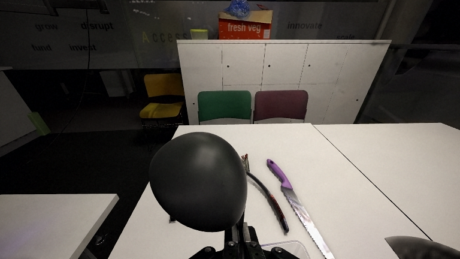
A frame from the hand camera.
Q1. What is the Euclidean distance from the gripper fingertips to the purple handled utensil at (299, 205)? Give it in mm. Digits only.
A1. 342

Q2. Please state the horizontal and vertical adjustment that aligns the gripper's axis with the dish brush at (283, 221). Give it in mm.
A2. right by 125, down by 99

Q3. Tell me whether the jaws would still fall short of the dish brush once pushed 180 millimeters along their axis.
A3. Yep

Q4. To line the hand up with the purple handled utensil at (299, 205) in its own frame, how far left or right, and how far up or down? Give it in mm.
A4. right by 186, down by 77

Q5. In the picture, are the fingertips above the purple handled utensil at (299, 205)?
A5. Nope

